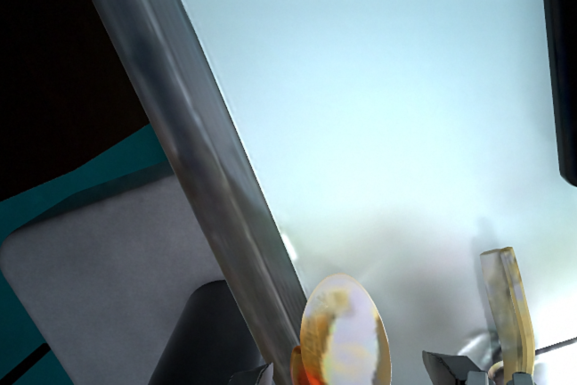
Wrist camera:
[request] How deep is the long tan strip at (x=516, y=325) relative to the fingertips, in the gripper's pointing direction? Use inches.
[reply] 0.8 inches forward.
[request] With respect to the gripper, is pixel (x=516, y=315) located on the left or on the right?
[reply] It's right for pixel (x=516, y=315).
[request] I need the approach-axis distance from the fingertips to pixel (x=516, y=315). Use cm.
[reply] Estimated 1.6 centimeters.
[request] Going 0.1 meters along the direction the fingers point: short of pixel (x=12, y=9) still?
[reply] yes
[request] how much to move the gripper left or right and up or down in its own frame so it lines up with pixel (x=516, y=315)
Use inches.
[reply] The alignment correction needed for pixel (x=516, y=315) in the gripper's own frame is 3.6 inches to the right and 0.7 inches up.
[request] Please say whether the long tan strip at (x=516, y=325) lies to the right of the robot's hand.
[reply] yes
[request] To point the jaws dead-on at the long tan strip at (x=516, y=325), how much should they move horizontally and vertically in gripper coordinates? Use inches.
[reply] You'd move 3.6 inches to the right and 0.4 inches up.
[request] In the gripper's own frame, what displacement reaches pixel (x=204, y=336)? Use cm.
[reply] In gripper coordinates, the offset from the fingertips to pixel (x=204, y=336) is 15.9 centimeters to the left, 8.2 centimeters down and 35.9 centimeters forward.
